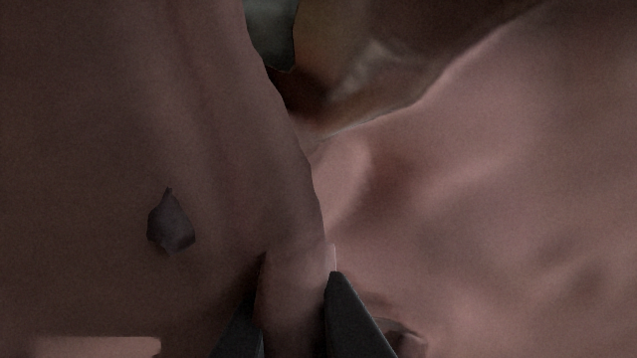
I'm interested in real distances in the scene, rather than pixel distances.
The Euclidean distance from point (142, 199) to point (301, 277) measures 1 in.
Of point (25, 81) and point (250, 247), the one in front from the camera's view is point (25, 81).
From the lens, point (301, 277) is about 4 in away.
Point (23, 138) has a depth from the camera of 3 in.
